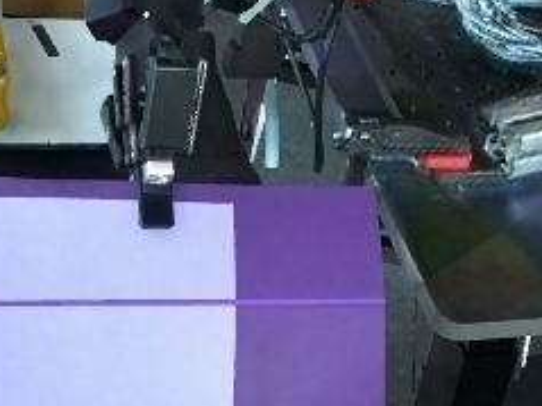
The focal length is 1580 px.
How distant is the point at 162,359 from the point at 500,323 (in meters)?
0.260

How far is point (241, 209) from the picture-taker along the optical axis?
3.232 feet

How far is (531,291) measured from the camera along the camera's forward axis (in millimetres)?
1116

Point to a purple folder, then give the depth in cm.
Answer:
(189, 377), 95.9 cm

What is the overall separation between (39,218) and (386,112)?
1.365 feet

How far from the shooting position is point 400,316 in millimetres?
2306

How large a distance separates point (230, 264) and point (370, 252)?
9.1 cm

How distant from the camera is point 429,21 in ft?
4.510

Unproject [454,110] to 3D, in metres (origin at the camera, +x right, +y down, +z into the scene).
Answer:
(0.148, -0.075, 1.269)

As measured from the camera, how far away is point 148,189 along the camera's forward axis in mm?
964

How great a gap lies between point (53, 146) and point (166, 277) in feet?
1.254

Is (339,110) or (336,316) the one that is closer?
(336,316)

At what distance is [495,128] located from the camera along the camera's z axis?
1257 millimetres

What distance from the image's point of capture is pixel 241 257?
979 mm

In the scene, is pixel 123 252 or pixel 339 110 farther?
pixel 339 110

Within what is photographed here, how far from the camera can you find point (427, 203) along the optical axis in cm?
118.3

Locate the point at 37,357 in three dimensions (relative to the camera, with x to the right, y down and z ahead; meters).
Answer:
(-0.135, 0.089, 0.928)
